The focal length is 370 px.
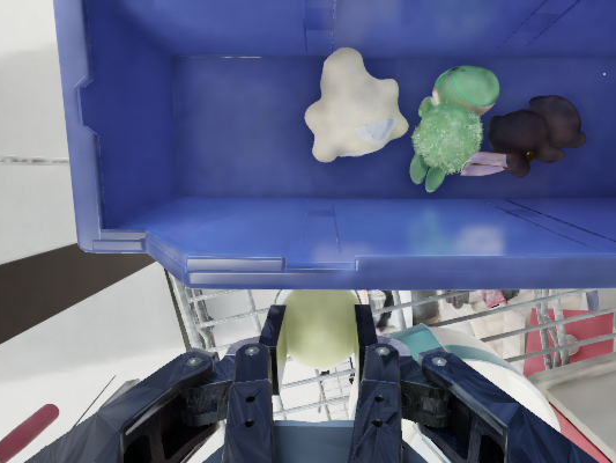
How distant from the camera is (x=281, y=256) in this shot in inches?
4.99

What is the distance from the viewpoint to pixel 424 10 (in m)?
0.189

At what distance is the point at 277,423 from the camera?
0.336ft

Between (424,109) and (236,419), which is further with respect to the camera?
(424,109)

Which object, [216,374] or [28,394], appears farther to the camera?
[28,394]

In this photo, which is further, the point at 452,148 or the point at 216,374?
the point at 452,148

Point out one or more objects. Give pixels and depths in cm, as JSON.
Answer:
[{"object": "green toy", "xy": [455, 114], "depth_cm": 21.8}, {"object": "brown toy", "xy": [531, 132], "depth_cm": 21.0}, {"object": "cream toy", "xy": [353, 127], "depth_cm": 21.7}]

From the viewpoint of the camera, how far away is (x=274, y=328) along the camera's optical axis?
15.2 centimetres

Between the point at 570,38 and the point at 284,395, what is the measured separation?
3.399 feet

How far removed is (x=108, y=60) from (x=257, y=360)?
0.167 meters

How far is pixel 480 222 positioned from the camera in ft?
0.628

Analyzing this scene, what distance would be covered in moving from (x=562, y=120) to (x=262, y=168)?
7.29 inches

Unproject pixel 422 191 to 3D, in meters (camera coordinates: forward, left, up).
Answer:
(0.250, -0.078, 0.027)

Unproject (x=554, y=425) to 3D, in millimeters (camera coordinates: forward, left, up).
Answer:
(209, -143, -113)

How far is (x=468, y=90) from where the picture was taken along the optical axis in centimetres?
21.3

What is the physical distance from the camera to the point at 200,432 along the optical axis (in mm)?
126

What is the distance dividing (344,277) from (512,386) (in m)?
0.208

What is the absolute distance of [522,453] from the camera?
85 millimetres
